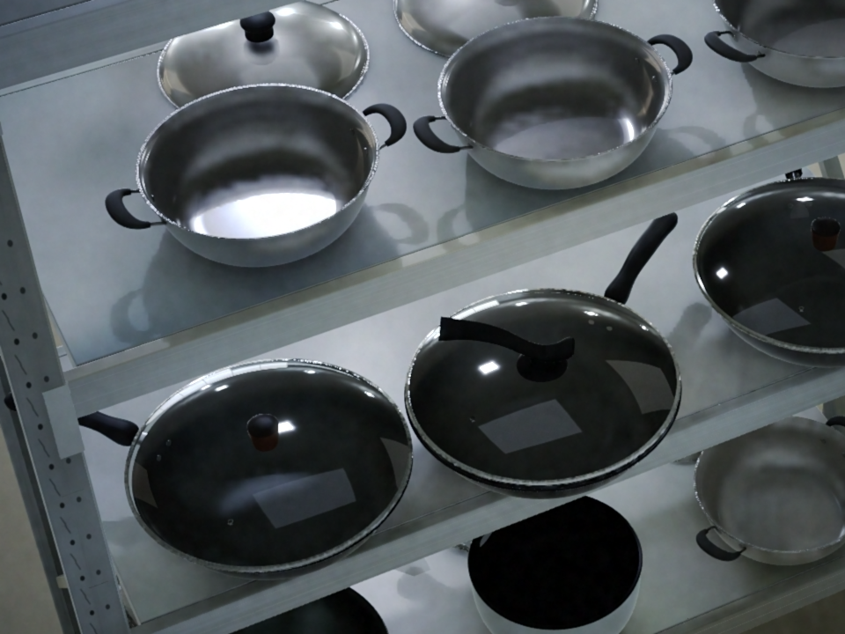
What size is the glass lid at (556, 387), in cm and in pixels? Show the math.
Physical size ≈ 32.9 cm
Edge pixels: (404, 387), (681, 387)
Size in the image = 681 - 404 = 277 px
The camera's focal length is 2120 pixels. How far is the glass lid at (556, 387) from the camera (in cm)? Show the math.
Depth = focal length × physical size / size in the image = 2120 × 32.9 / 277 = 251.8 cm
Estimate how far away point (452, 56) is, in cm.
235.3
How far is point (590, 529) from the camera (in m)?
2.956
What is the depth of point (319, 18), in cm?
248.9
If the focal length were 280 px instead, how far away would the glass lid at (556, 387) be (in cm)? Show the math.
Depth = focal length × physical size / size in the image = 280 × 32.9 / 277 = 33.3 cm
